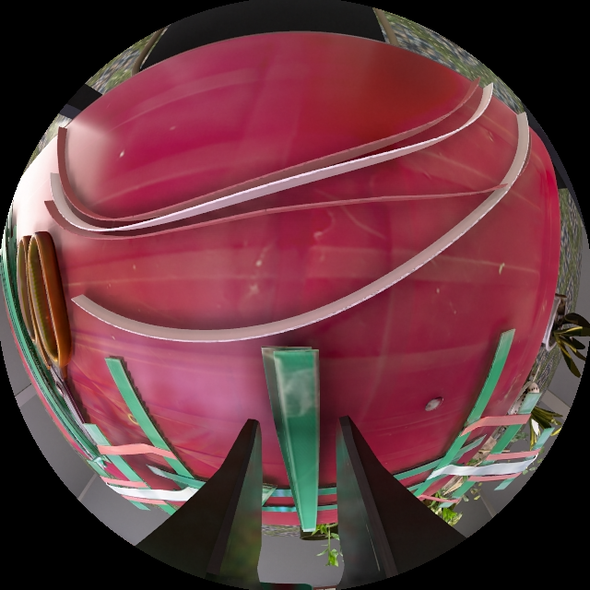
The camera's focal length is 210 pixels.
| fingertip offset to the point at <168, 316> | Left 2.1 in / up 2.1 in / forward 0.3 in. |
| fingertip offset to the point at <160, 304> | Left 2.2 in / up 2.3 in / forward 0.2 in. |
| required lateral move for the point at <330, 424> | Right. |
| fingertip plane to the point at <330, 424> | 0.4 in. |
